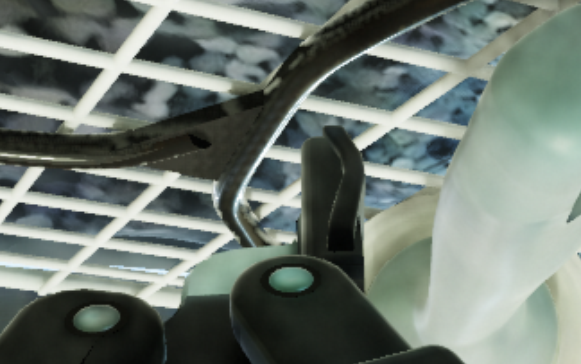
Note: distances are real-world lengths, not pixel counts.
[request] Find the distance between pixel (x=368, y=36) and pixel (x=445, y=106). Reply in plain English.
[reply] About 0.872 m apart.
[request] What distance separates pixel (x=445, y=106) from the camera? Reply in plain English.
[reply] That's 1.051 m.
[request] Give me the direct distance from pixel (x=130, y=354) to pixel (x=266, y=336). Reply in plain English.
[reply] That's roughly 0.012 m.
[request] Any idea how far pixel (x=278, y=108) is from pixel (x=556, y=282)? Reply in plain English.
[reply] Around 0.087 m, point to point.
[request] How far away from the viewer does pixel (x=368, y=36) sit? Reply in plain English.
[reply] Maybe 0.188 m.
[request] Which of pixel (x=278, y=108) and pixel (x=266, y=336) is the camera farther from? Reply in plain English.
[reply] That's pixel (x=278, y=108).
